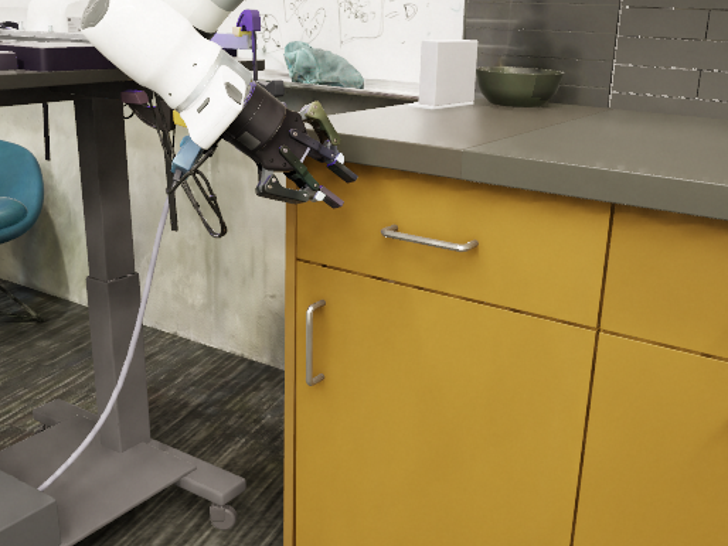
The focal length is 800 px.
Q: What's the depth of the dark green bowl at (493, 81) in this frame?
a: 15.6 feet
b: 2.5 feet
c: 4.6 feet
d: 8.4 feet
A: c
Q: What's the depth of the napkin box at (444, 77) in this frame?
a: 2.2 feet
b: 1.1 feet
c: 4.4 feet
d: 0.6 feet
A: c
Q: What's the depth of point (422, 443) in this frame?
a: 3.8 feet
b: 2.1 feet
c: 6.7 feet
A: a
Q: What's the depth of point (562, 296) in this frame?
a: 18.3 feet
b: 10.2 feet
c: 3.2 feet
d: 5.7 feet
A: c
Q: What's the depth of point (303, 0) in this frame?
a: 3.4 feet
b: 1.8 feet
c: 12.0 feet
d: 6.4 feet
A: d
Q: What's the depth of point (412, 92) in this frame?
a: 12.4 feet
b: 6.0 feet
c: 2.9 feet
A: b
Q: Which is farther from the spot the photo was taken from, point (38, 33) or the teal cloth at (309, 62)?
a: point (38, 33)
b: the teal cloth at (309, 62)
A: b
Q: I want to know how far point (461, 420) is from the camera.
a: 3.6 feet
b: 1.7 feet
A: a
